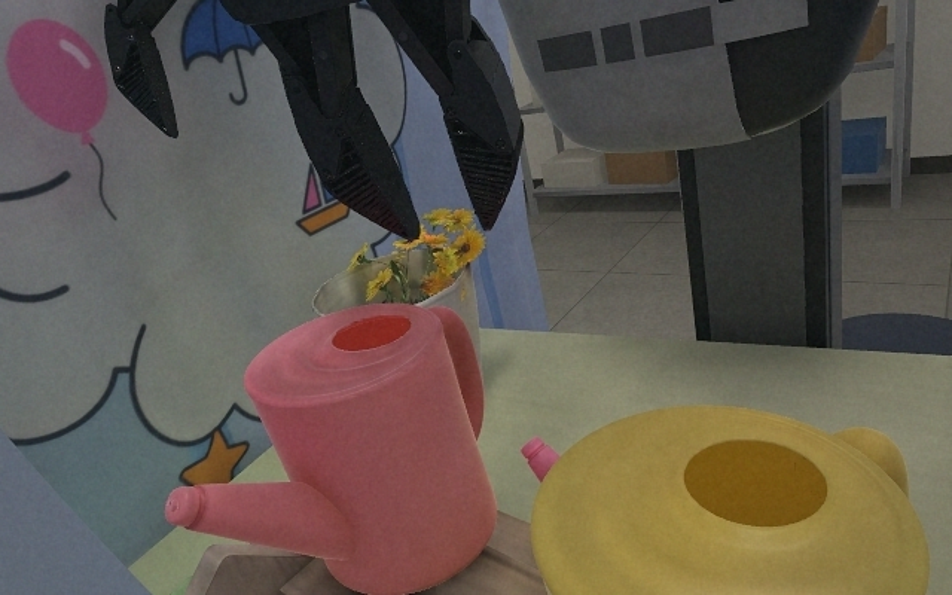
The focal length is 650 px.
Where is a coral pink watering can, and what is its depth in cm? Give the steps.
Location: (402, 400)
Endpoints: (315, 557), (406, 303)
Span in pixels = √((406 - 315)² + (557 - 303)²) = 270 px
Real span ≈ 12.7 cm
Depth = focal length × real span / span in pixels = 650 × 12.7 / 270 = 30.6 cm
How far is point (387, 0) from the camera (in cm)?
23.8
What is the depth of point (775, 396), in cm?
61.5
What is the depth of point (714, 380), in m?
0.660
